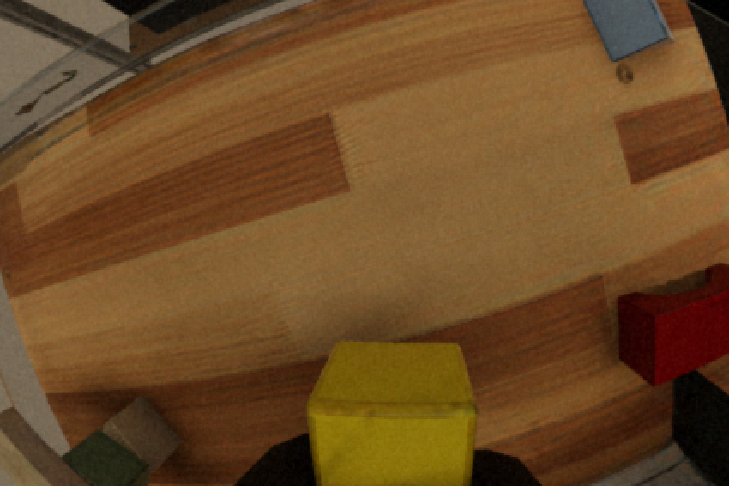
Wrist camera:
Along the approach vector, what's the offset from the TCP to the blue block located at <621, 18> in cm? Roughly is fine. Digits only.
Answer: 7
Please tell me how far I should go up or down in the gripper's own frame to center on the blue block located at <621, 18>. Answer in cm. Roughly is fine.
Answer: up by 13
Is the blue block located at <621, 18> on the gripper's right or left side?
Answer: right
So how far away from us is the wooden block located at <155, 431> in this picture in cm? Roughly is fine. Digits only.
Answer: 14
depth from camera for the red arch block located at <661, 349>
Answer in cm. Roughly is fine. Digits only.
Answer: 12
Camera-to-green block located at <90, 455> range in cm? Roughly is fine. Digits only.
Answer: 10
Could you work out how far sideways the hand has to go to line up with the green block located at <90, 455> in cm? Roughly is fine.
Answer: left by 13
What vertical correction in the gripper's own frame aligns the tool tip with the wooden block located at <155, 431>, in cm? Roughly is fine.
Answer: down by 5
